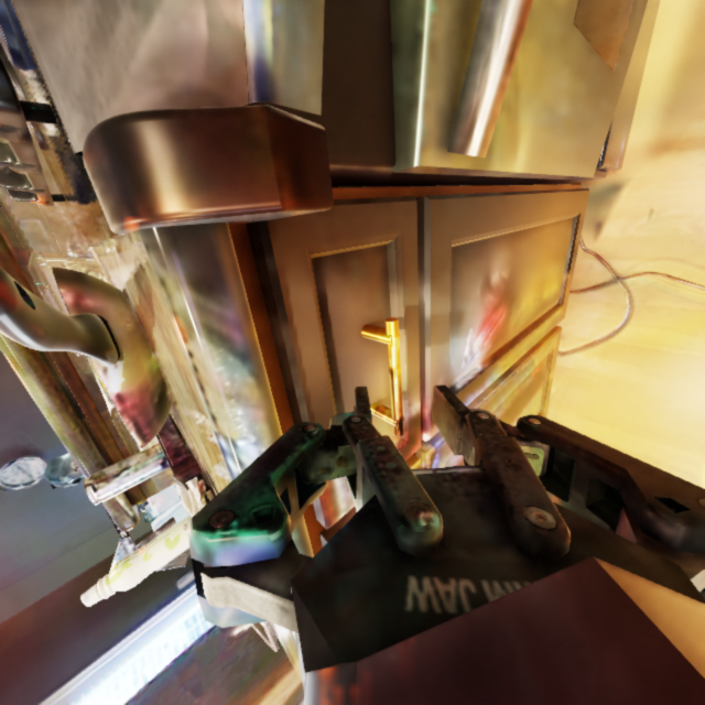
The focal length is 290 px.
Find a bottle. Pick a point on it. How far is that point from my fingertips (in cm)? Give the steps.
Where the fingertips would meet: pixel (399, 401), depth ~ 16.7 cm
Bottle: pixel (158, 552), depth ~ 50.5 cm
Forward = object depth - fingertip depth = 50.5 - 16.7 = 33.8 cm
Right of the fingertips ~ -37.0 cm
Down from the fingertips ~ 32.4 cm
Total distance = sqrt(forward**2 + right**2 + down**2) = sqrt(33.8**2 + (-37.0)**2 + 32.4**2) = 59.7 cm
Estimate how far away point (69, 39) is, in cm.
9.9
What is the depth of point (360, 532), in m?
0.07
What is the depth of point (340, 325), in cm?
22.7
